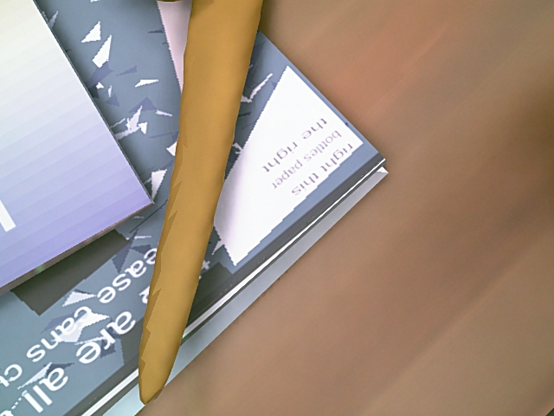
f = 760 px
Question: camera to the spot at (403, 315) distance pls
Answer: ~337 millimeters

Question: Roughly how far is the spot at (40, 100) from the spot at (439, 97) in the actual scene?
Answer: ~176 millimeters

Question: Depth of the spot at (233, 404) from the viewer?
Answer: ~334 millimeters

Question: I want to know how far the spot at (323, 266) is from the camera.
Answer: ~338 millimeters

Question: Say the depth of the spot at (439, 97).
Answer: ~342 millimeters

Question: At what distance from the camera does the spot at (492, 221) appear?
Answer: ~339 millimeters

